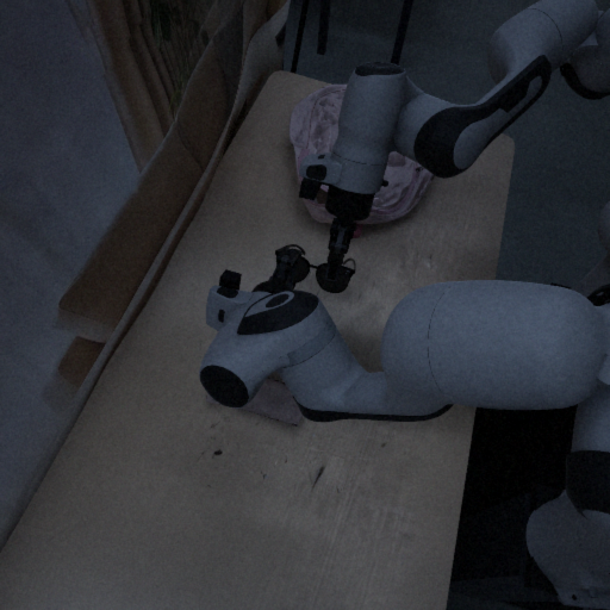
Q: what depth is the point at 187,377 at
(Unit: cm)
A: Maybe 102.4 cm.
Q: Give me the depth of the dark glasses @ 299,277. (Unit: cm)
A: About 93.2 cm.
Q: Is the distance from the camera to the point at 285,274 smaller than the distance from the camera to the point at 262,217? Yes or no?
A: yes
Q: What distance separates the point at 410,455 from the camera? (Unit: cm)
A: 97.3 cm or so.
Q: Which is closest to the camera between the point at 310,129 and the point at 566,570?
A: Closer: the point at 566,570
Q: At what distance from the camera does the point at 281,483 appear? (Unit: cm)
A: Estimated at 93.6 cm.
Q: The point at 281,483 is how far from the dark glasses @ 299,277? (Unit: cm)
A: Straight line: 37.0 cm.
